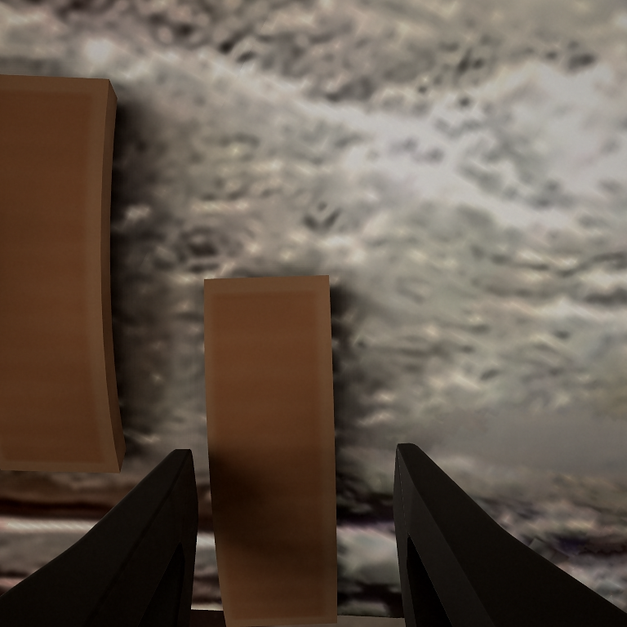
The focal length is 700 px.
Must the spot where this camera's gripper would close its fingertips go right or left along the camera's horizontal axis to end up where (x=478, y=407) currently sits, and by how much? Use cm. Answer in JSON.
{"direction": "right", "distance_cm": 3.4}

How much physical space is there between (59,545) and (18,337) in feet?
0.155

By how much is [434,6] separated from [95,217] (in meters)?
0.064

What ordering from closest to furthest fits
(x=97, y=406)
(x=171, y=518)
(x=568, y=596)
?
(x=568, y=596) < (x=171, y=518) < (x=97, y=406)

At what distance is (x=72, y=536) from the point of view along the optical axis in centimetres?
13.5

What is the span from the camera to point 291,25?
0.376ft

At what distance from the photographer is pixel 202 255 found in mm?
123

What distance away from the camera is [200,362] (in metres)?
0.128

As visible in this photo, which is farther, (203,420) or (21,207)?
(203,420)

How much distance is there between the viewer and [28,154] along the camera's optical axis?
0.108 m

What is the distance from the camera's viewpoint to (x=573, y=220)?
12.3 cm

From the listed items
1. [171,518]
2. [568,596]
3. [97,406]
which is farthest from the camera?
[97,406]

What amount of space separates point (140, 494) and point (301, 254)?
50 millimetres

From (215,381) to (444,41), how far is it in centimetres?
6.7

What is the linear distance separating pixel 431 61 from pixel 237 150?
3.5 cm

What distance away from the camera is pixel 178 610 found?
0.100m

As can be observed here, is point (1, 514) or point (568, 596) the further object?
point (1, 514)

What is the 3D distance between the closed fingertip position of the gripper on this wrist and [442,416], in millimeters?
31

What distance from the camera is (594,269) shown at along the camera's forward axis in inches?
4.92

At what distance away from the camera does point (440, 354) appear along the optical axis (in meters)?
0.128

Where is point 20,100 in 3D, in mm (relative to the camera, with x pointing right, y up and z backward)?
(-45, 33, -109)

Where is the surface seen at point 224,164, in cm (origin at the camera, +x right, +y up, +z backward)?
(-1.5, 2.5, -12.0)

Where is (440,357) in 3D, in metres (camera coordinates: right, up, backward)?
(0.023, -0.008, -0.128)

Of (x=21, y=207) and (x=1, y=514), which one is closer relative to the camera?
(x=21, y=207)

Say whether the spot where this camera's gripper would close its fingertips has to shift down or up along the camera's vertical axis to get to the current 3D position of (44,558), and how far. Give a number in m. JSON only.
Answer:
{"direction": "down", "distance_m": 0.020}

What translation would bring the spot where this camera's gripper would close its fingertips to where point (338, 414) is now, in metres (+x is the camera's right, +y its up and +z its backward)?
(0.008, 0.008, -0.014)
